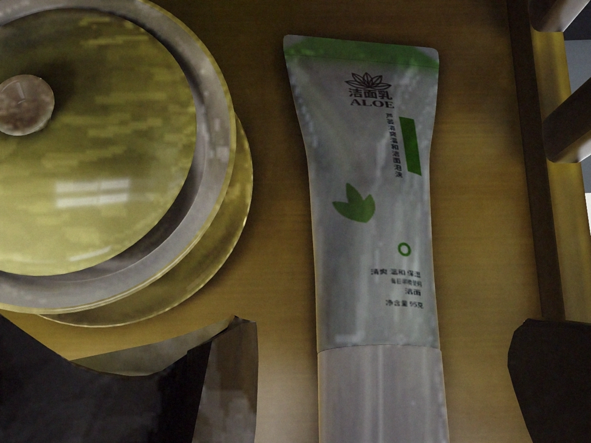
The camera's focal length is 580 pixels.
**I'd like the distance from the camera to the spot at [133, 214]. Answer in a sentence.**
The distance between the lens and the spot at [133, 214] is 0.142 meters.

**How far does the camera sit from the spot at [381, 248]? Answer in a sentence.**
From the lens, the spot at [381, 248] is about 0.170 meters away.

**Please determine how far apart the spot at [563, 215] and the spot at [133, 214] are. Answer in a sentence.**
The Euclidean distance from the spot at [563, 215] to the spot at [133, 214] measures 0.140 meters.

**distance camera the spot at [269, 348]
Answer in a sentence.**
The spot at [269, 348] appears at a camera distance of 0.200 meters.

